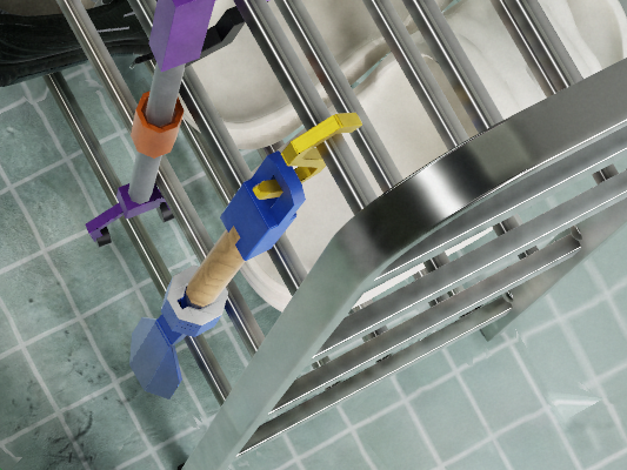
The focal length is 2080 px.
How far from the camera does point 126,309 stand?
129.1 cm

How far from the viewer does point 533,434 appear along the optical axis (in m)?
1.319

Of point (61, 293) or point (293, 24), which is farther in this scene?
point (61, 293)

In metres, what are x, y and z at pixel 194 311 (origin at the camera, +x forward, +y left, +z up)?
(1.044, 0.060, -0.039)

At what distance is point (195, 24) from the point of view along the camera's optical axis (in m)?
0.836

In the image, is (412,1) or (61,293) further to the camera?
(61,293)

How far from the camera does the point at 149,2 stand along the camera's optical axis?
965 mm

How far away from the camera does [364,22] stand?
3.670ft

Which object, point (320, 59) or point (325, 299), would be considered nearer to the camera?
point (325, 299)

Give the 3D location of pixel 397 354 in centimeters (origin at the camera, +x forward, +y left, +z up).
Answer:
(123.5, -5.0, -7.1)

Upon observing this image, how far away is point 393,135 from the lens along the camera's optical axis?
3.625ft

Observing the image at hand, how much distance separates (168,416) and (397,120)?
279mm

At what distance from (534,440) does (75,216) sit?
0.322 meters

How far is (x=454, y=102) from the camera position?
3.666 ft

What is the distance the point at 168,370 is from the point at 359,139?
0.245m

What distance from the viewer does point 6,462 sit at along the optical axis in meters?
1.259

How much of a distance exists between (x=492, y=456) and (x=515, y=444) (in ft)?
0.062
